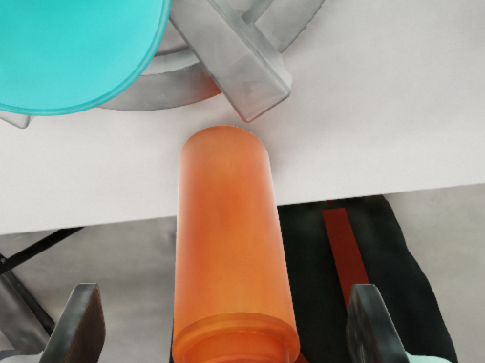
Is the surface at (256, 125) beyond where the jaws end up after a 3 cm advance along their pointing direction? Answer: yes
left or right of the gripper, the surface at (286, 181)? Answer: right
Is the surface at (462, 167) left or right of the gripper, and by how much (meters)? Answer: right: 0.092 m
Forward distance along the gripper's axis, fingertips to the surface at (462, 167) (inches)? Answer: 2.1 in
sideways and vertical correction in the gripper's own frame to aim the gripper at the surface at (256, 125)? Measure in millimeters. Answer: right: 10 mm, then up: 39 mm
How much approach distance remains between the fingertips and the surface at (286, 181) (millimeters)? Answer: 57 mm
